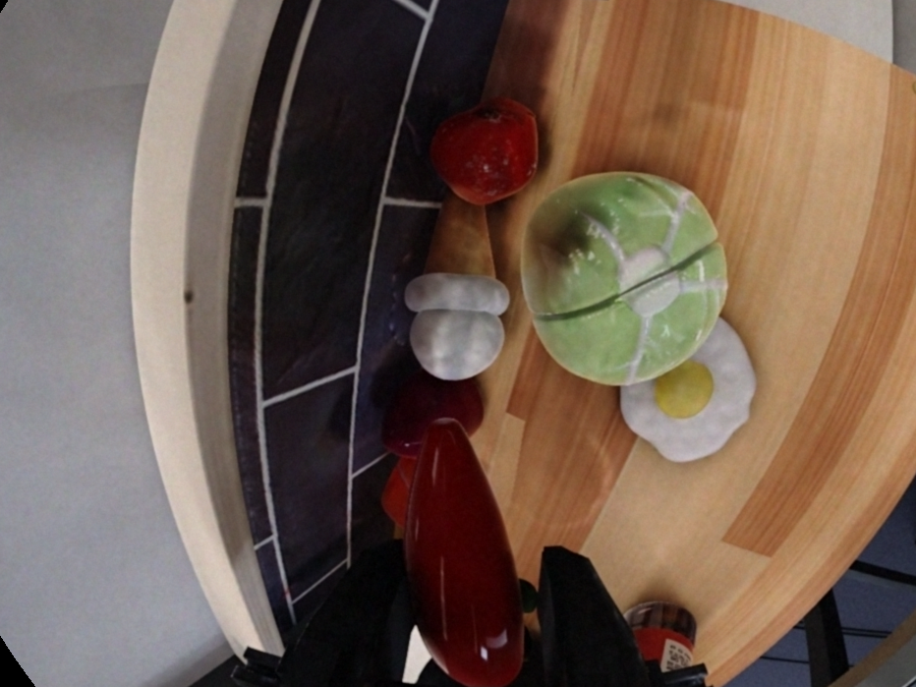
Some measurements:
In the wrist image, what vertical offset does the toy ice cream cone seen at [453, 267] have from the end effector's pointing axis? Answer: Estimate: 2.9 in up.
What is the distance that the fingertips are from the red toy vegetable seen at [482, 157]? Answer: It's 4.9 in.
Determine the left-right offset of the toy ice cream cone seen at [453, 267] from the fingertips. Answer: Around 0.4 in left.
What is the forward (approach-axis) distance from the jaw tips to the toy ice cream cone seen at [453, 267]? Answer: Approximately 2.7 in.
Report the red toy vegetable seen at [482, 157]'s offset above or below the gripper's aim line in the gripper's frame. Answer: It's 4.4 in up in the gripper's frame.
